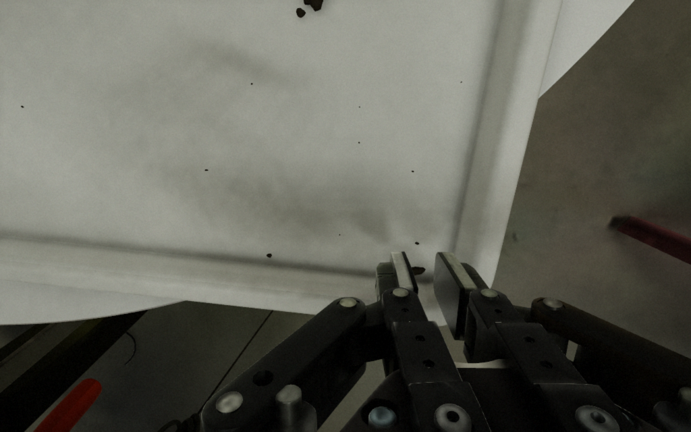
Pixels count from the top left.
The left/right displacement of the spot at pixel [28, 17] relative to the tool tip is 18 centimetres left.
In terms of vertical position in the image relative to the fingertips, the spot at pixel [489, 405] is further down.
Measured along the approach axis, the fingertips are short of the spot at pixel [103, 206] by 3 centimetres.
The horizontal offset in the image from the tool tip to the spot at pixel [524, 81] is 4 centimetres right.
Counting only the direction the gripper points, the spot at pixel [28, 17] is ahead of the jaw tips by 3 centimetres.
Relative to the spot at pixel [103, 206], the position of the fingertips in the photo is lower.
